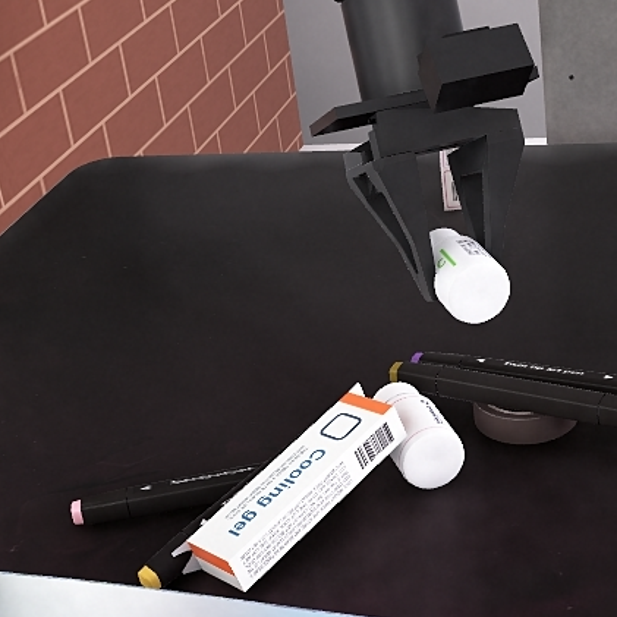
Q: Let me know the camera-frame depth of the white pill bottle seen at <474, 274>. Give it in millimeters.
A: 659 mm
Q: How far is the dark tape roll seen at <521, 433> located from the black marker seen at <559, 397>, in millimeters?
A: 30 mm
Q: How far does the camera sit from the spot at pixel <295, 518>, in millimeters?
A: 656 mm
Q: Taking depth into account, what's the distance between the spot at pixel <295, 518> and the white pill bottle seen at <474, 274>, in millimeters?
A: 145 mm
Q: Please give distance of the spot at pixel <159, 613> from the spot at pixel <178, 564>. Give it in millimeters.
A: 161 mm
